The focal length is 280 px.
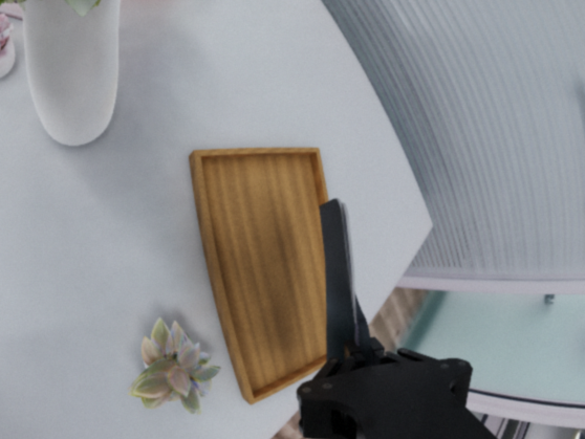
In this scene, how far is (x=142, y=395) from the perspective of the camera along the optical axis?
8.30 inches

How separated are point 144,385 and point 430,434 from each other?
0.842 ft

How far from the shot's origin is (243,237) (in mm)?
365

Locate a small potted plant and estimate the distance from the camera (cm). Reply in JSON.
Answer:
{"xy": [180, 377], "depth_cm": 24.0}

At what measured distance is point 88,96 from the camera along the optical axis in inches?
6.90

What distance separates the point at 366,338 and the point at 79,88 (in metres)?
0.274

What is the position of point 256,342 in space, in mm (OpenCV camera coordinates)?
(-50, 167, 360)

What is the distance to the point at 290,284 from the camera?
0.402 m

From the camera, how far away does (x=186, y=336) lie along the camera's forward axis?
25.9 cm

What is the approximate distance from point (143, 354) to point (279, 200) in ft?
0.880

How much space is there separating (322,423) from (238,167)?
0.323 meters

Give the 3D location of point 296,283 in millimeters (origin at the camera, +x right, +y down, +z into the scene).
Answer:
(5, 94, 407)

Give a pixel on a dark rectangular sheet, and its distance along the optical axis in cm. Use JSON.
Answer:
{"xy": [339, 259], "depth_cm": 19.8}

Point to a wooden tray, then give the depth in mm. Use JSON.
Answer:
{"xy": [321, 188], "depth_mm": 433}

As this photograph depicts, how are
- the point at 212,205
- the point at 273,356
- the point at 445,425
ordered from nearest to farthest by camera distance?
the point at 445,425 → the point at 212,205 → the point at 273,356

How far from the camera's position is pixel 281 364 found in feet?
1.243

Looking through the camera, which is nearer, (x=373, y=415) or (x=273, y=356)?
(x=373, y=415)

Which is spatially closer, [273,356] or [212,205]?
[212,205]

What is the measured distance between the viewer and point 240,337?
1.140ft

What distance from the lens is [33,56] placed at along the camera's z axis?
4.33 inches
